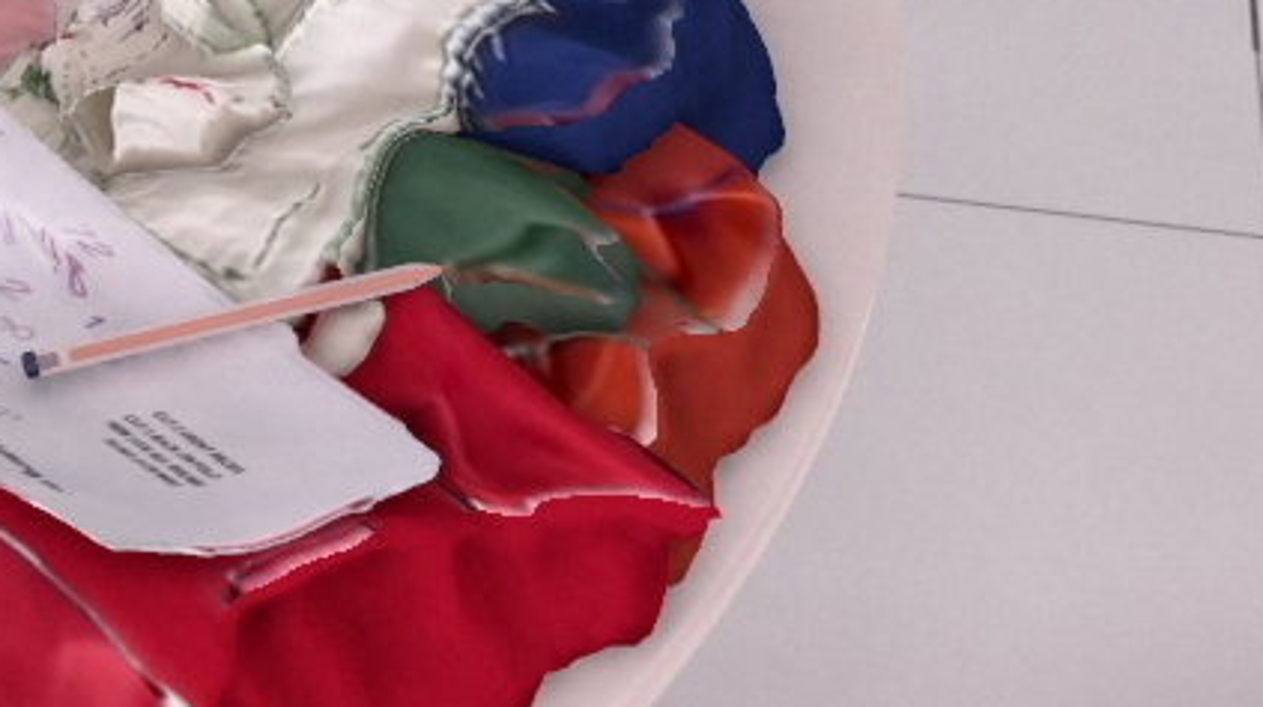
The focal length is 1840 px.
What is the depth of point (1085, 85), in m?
1.66
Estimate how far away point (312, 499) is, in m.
0.48
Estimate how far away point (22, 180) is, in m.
0.56
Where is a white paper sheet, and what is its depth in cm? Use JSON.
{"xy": [201, 422], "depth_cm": 50.9}
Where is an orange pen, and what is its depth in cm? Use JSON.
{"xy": [189, 323], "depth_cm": 52.0}
